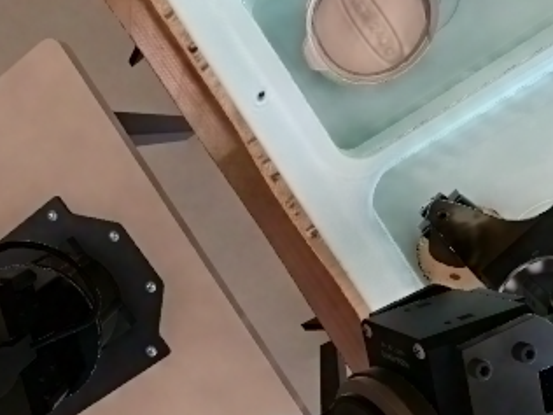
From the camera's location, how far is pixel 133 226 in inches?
18.28

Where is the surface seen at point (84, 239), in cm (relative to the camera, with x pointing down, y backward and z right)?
(2.5, -46.3, -15.4)

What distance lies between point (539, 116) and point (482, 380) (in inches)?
11.01

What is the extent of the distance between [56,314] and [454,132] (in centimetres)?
27.2

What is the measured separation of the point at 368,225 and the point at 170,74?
18.8 cm

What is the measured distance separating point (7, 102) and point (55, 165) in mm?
64

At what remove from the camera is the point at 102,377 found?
47.6cm

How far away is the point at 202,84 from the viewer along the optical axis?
0.441 meters

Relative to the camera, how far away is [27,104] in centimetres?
45.6

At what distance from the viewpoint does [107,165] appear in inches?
18.08

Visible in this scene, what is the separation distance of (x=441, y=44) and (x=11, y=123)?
313 millimetres

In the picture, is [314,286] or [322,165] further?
[314,286]

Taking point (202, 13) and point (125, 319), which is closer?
point (202, 13)

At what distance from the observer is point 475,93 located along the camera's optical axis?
1.120 ft

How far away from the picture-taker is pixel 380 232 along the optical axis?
1.164 feet

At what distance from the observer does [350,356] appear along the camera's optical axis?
0.461 metres

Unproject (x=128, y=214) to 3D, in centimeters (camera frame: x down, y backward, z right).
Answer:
(0.6, -46.3, -11.8)

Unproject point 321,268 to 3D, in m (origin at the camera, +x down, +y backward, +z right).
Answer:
(0.045, -0.454, 0.028)

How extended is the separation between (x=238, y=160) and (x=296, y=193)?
0.105 meters

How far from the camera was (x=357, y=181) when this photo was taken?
0.350 metres
